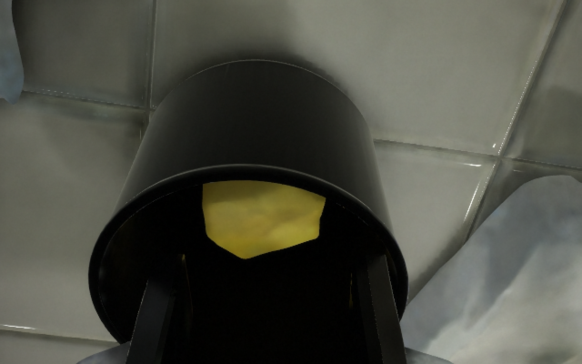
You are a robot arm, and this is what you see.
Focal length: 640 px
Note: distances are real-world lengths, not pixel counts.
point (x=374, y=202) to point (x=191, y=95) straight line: 2 inches
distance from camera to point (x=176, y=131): 6 inches
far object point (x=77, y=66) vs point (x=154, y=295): point (x=77, y=66)
